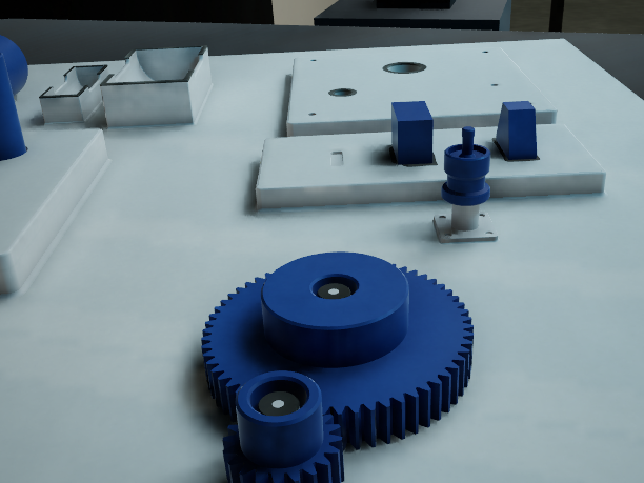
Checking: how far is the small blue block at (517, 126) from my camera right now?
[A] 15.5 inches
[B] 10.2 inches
B
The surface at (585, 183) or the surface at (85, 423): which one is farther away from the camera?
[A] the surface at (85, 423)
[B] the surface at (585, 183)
B
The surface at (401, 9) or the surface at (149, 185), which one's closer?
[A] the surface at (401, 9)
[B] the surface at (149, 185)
B
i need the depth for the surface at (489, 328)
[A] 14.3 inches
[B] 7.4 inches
B
